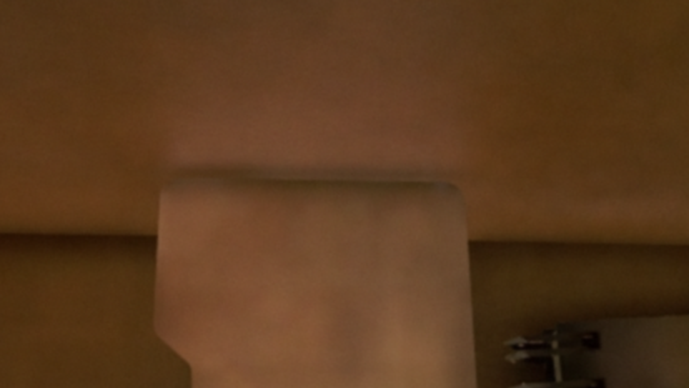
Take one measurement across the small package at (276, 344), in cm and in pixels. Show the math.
Physical size ≈ 4.6 cm
Edge pixels: (168, 344), (474, 344)
Apparent size = 474 - 168 = 306 px
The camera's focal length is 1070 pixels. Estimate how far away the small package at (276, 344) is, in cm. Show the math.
Distance from the camera = focal length * physical size / apparent size = 1070 * 4.6 / 306 = 16.1 cm
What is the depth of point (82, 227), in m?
0.203
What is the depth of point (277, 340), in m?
0.160
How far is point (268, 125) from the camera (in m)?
0.146
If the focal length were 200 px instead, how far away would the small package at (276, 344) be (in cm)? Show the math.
Distance from the camera = focal length * physical size / apparent size = 200 * 4.6 / 306 = 3.0 cm
